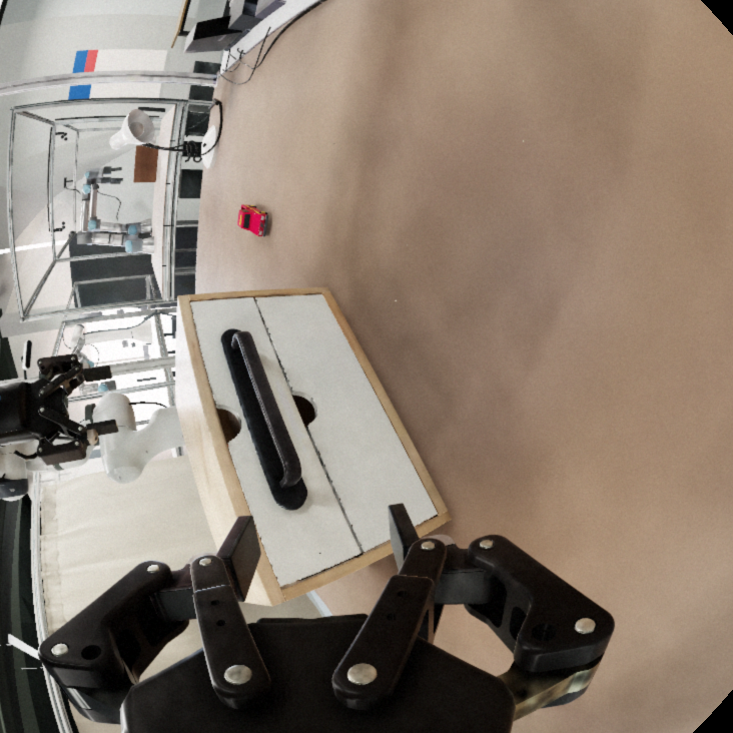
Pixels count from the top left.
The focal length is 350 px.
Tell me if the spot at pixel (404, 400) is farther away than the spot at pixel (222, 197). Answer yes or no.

no

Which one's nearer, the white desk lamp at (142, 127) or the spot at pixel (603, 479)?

spot at pixel (603, 479)

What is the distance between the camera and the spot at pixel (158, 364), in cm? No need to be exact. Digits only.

136

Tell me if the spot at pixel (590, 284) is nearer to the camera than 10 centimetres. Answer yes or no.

no

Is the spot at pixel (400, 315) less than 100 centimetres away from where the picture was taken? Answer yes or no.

yes

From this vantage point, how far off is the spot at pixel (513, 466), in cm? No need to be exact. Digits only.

29

